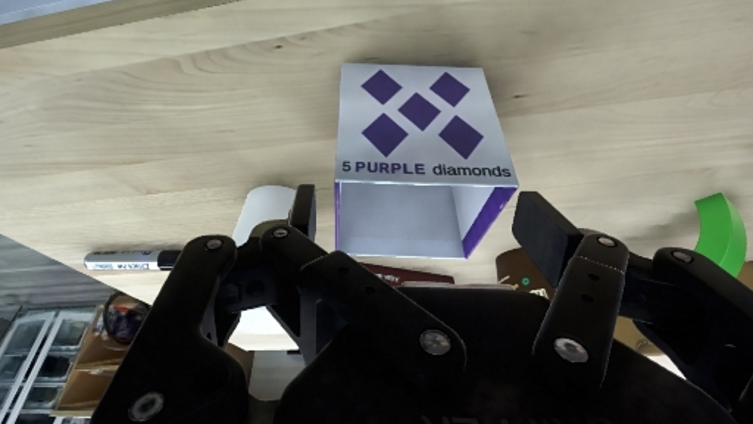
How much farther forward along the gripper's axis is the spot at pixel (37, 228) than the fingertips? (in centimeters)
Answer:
18.2cm.
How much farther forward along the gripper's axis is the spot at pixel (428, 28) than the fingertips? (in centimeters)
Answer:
4.8cm.
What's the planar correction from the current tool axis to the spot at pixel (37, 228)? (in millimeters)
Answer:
356mm left; 127mm down.
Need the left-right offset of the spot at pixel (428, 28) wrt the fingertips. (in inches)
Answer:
0.5in right.
